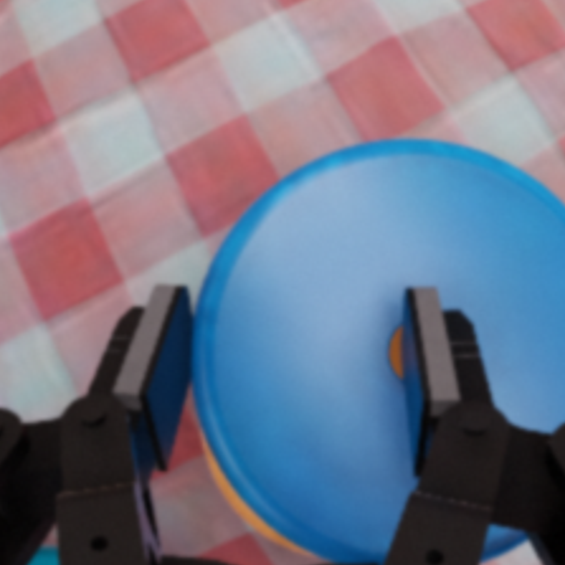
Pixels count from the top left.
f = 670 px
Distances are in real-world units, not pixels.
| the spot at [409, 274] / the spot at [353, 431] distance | 4 cm |
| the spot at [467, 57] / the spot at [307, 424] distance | 15 cm |
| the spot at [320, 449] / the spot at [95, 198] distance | 12 cm |
